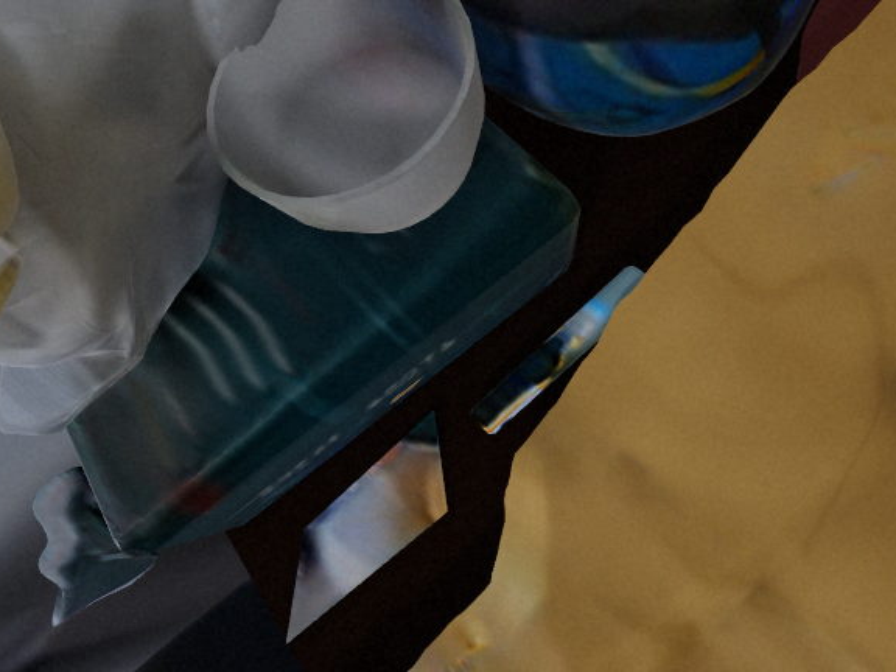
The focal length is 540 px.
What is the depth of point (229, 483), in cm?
23.4
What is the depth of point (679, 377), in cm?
25.4
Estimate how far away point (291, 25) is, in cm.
20.9
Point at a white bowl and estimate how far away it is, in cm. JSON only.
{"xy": [341, 91], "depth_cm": 22.9}
